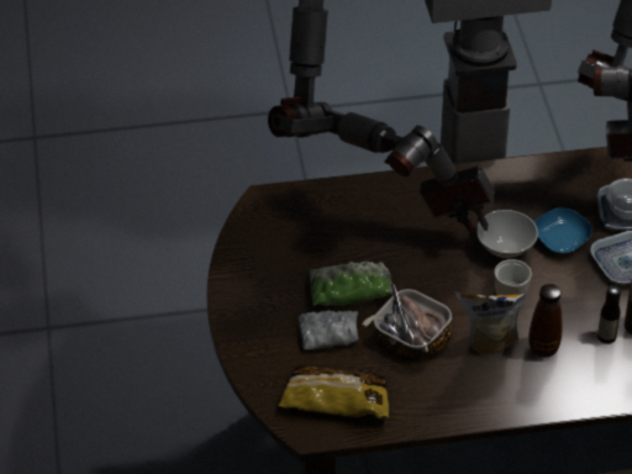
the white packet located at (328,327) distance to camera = 4.30 m
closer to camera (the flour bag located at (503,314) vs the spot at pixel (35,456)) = The flour bag located at (503,314)
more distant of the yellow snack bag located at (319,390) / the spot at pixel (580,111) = The spot at pixel (580,111)
